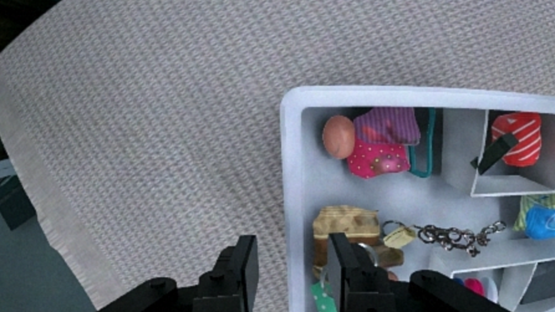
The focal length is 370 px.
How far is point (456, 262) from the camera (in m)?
0.190
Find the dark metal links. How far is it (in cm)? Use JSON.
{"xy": [436, 231], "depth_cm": 16.5}
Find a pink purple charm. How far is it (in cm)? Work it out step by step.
Position in the image: (376, 134)
Opposite edges: (323, 142), (431, 142)
Span in pixels = 431 - 323 = 108 px
Actual span ≈ 5.6 cm
Distance = focal length * actual span / span in pixels = 370 * 5.6 / 108 = 19.2 cm
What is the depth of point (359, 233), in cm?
19.6
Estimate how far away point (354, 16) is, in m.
0.352
